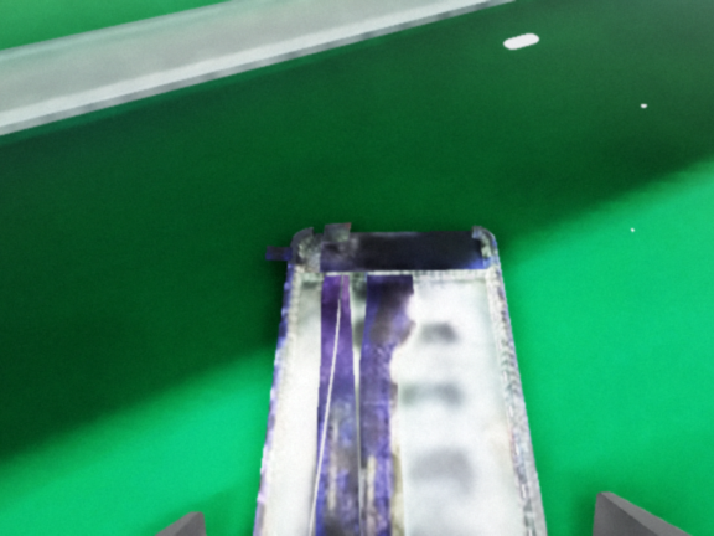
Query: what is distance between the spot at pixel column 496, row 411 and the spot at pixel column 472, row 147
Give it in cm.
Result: 11.8 cm
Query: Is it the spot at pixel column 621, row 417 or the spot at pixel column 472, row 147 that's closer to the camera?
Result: The spot at pixel column 621, row 417
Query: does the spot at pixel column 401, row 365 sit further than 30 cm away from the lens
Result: No
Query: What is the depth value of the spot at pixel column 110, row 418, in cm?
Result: 14.2 cm
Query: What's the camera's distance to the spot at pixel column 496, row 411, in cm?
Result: 12.8 cm
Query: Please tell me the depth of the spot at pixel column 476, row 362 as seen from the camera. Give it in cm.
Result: 13.7 cm
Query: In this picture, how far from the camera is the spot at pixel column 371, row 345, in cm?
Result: 14.2 cm
